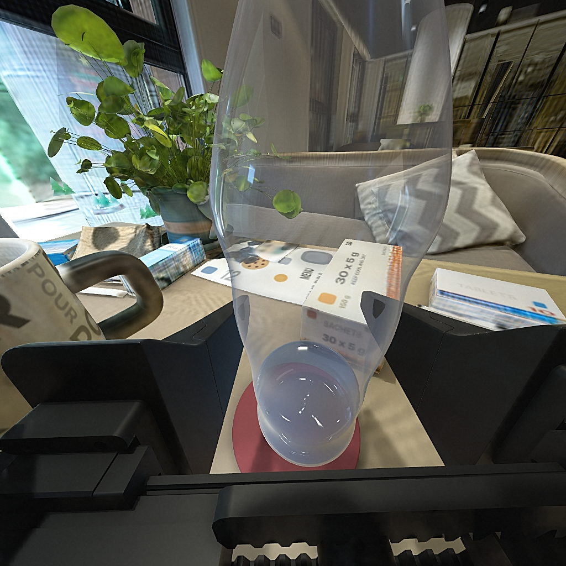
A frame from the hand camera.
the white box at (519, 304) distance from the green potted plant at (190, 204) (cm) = 46
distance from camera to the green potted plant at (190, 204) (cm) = 35
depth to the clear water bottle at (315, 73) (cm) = 3
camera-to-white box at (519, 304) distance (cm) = 20
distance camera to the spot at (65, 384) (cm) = 4
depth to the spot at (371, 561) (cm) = 3
